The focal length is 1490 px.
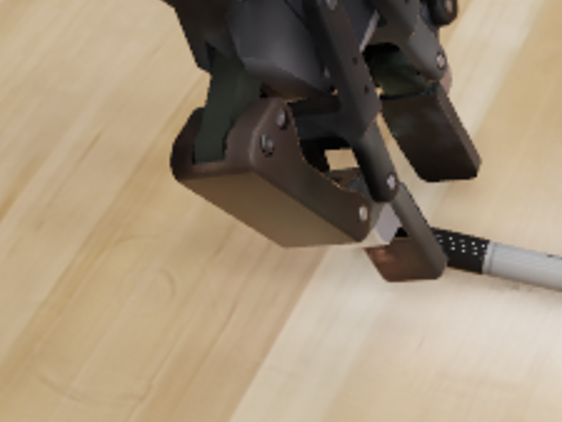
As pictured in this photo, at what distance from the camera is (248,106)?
0.38 m

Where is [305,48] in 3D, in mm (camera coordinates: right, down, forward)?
(7, -43, 399)

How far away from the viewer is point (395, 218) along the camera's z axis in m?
0.44

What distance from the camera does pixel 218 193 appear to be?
38.9cm

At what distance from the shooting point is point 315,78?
404 millimetres

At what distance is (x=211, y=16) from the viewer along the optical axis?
0.38 metres

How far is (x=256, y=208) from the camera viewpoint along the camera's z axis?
396 millimetres

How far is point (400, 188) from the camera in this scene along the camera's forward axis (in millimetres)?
434

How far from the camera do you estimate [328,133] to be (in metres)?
0.42

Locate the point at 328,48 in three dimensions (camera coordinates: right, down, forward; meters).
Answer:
(0.013, -0.043, 0.400)

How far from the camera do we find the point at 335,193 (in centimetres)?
40.0

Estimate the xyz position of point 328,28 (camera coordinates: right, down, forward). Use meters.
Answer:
(0.013, -0.048, 0.397)
